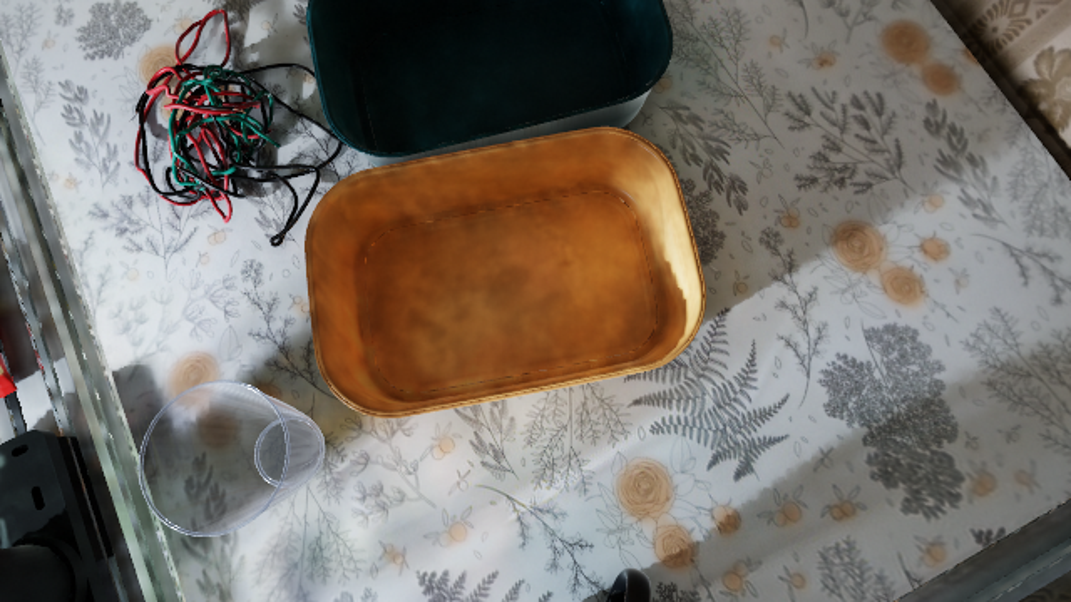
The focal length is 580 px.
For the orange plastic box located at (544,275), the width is 0.164 meters.
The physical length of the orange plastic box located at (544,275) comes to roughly 0.249 meters.
